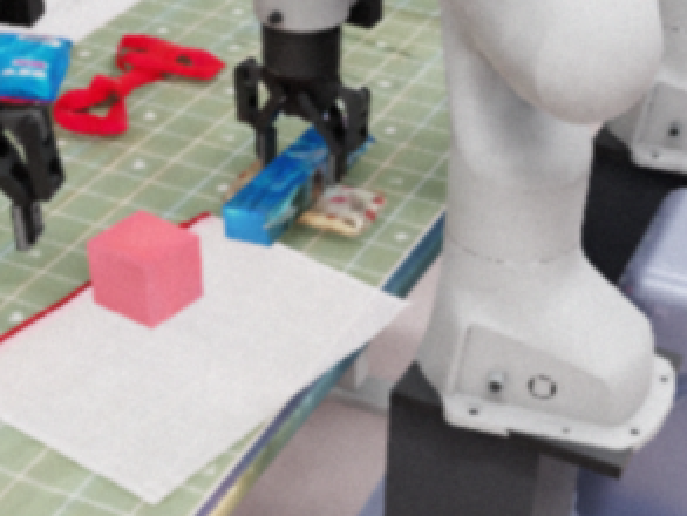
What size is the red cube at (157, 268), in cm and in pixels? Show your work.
Real size ≈ 9.9 cm
Edge pixels: (89, 273), (201, 266)
Size in the image = √((201 - 89)² + (273 - 266)²) = 112 px
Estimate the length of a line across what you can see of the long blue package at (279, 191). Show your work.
Real size ≈ 5.9 cm
Edge pixels: (261, 171), (301, 215)
Size in the image = √((301 - 261)² + (215 - 171)²) = 59 px
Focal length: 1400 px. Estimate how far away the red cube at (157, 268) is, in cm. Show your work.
Depth = focal length × real size / size in the image = 1400 × 9.9 / 112 = 123.8 cm
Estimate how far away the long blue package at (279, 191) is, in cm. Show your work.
Depth = focal length × real size / size in the image = 1400 × 5.9 / 59 = 140.0 cm
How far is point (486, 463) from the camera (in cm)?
119.5
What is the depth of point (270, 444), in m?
1.14
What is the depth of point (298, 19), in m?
1.25
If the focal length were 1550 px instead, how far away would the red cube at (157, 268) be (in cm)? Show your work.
Depth = focal length × real size / size in the image = 1550 × 9.9 / 112 = 137.0 cm
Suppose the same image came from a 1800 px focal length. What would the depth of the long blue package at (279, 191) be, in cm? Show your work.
Depth = focal length × real size / size in the image = 1800 × 5.9 / 59 = 180.0 cm
